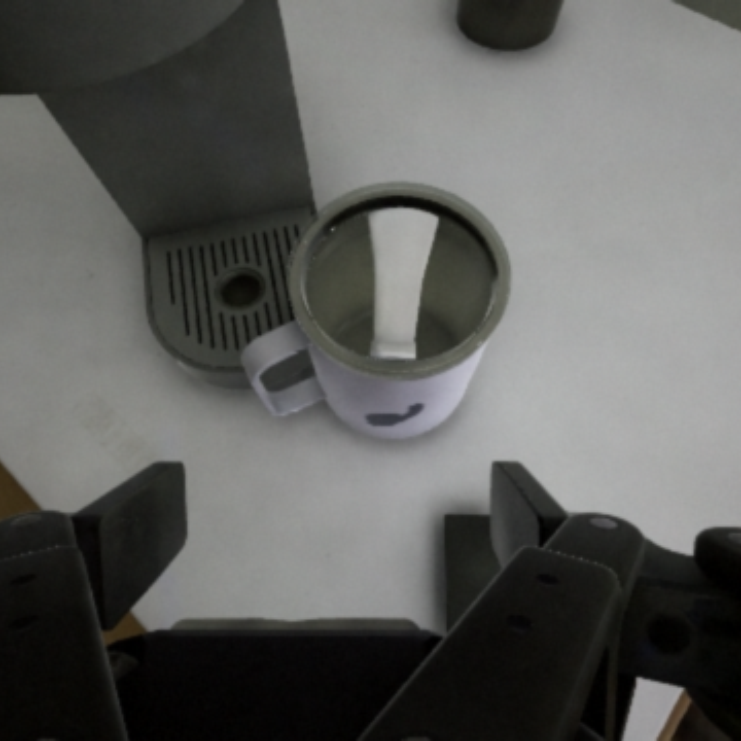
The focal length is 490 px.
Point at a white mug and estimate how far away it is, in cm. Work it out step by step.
Position in the image: (348, 385)
Opposite edges: (245, 367), (462, 393)
Apparent span = sqrt((462 - 245)**2 + (393 - 367)**2) = 219 px
Physical span ~ 10.0 cm
Distance from the camera = focal length * physical span / apparent span = 490 * 10.0 / 219 = 22.4 cm
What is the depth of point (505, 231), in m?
0.328
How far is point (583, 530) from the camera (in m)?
0.075
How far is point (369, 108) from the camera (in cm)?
37.3
